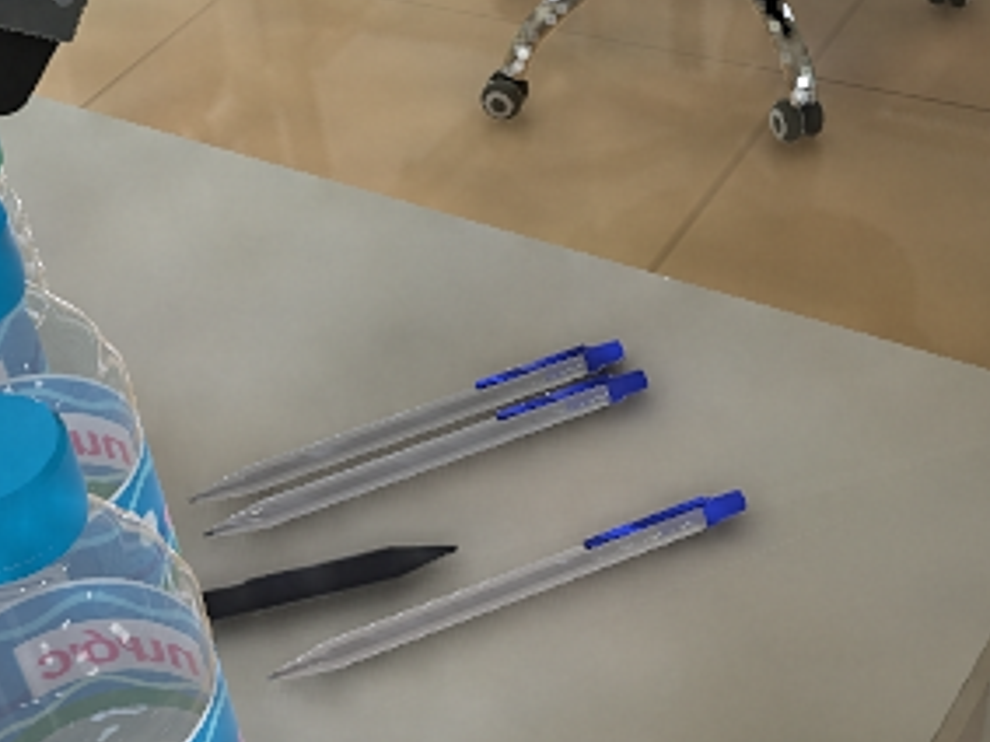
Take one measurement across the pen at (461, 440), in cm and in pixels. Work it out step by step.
True span ≈ 14.0 cm
Edges: (203, 533), (646, 375)
Span in pixels = √((646 - 203)² + (533 - 375)²) = 470 px
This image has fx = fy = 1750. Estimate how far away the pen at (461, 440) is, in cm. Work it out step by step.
Distance = focal length · true span / span in pixels = 1750 · 14.0 / 470 = 52.1 cm
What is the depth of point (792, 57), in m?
1.90
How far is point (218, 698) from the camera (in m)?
0.33
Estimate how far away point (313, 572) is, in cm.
47.6
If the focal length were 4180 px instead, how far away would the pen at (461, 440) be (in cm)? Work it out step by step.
Distance = focal length · true span / span in pixels = 4180 · 14.0 / 470 = 124.5 cm
